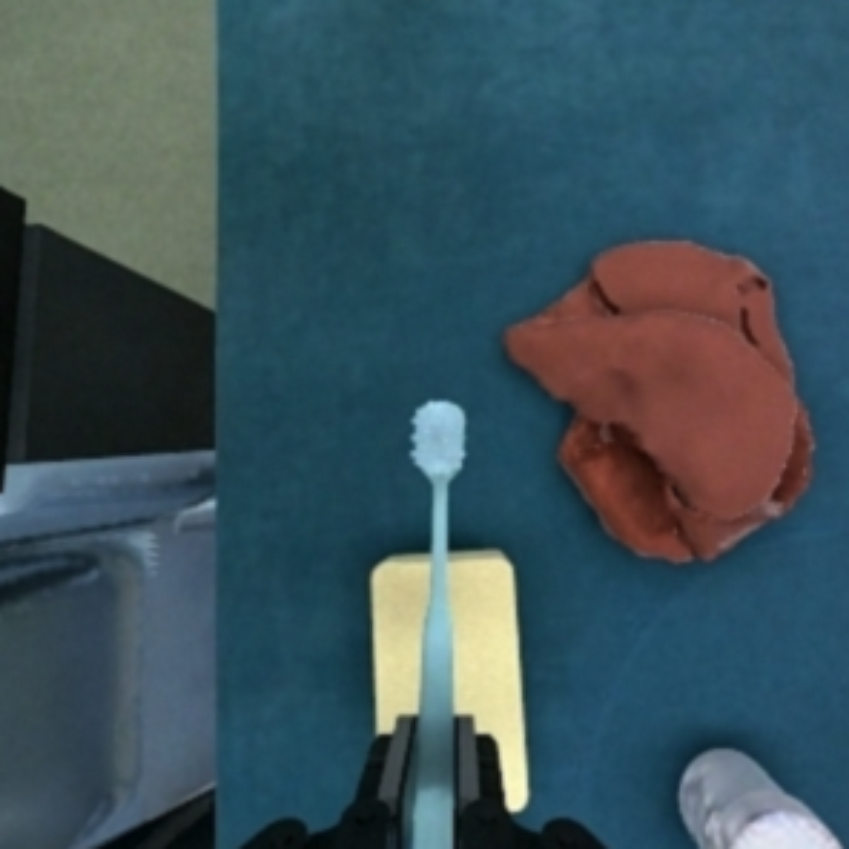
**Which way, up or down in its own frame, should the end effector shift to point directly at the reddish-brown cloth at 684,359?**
up

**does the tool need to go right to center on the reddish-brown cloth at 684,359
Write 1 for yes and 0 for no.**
1

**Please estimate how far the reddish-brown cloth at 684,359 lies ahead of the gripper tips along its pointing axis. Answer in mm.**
77

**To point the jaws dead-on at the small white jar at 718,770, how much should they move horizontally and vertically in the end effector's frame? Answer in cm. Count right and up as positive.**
+13, -6

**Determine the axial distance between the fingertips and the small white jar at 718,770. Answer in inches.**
3

